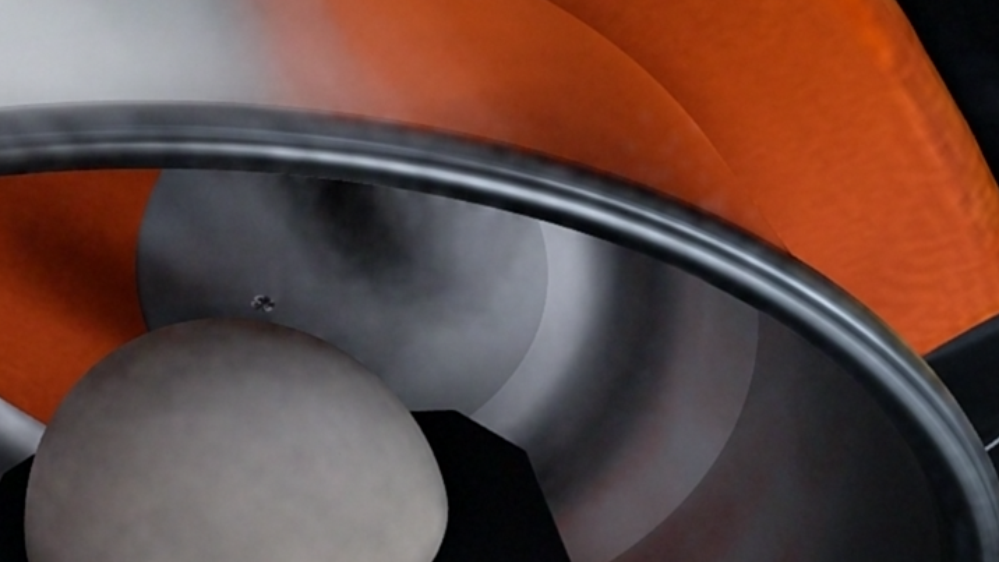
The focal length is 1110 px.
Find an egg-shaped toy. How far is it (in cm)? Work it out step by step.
Location: (260, 476)
Opposite edges: (25, 543), (440, 543)
Span in the image = 440 - 25 = 415 px
True span ≈ 3.4 cm
Distance = focal length * true span / span in the image = 1110 * 3.4 / 415 = 9.1 cm
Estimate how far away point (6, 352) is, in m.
0.132
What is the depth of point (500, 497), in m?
0.099
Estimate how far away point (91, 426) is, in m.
0.086
